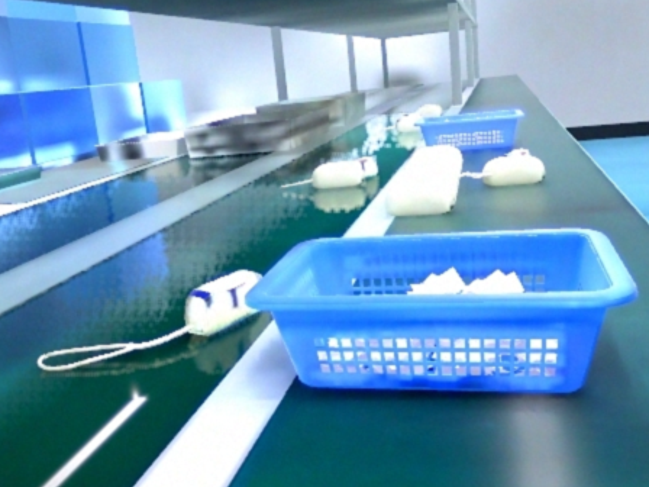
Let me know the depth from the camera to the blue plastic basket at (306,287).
53.4 cm

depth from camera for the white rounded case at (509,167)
110.1 cm

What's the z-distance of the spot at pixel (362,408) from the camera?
43.6 cm

